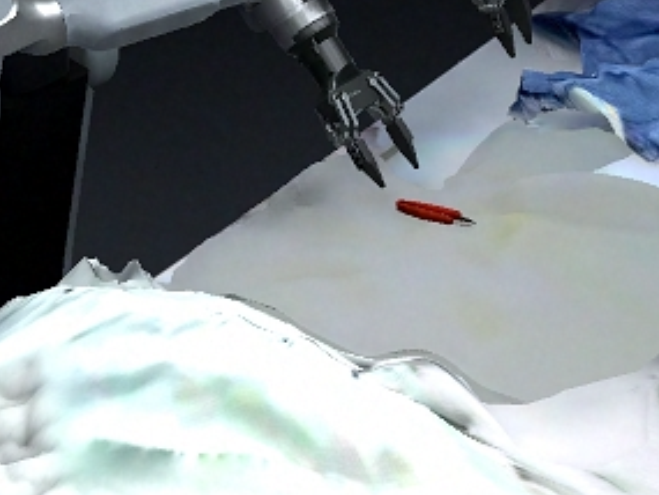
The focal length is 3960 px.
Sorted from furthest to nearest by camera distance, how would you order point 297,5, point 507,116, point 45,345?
1. point 507,116
2. point 297,5
3. point 45,345

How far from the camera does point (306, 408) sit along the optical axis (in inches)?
157.56

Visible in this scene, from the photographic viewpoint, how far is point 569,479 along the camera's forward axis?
4005mm

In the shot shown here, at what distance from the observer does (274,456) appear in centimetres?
390.7

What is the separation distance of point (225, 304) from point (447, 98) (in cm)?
73.0

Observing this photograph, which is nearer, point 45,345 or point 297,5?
point 45,345

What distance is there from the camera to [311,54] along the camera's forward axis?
4484mm

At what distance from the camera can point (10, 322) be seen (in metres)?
4.21

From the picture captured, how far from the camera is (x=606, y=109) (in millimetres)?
4765

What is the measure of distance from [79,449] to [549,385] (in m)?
0.58

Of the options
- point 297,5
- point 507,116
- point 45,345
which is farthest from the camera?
point 507,116

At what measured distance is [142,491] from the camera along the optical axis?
12.537 feet

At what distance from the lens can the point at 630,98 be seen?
4778 millimetres

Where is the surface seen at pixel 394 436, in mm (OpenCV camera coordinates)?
(65, 189, 3978)

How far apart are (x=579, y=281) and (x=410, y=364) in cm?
31.2

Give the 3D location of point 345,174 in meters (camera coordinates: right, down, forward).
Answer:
(0.019, -0.085, 4.637)

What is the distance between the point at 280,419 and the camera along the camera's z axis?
13.045 ft

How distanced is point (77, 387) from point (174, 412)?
4.55 inches

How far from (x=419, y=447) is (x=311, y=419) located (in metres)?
0.11

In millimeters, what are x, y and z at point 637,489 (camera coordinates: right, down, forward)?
(311, 244, 3996)

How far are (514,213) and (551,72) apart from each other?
0.51 m

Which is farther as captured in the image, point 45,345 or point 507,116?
point 507,116
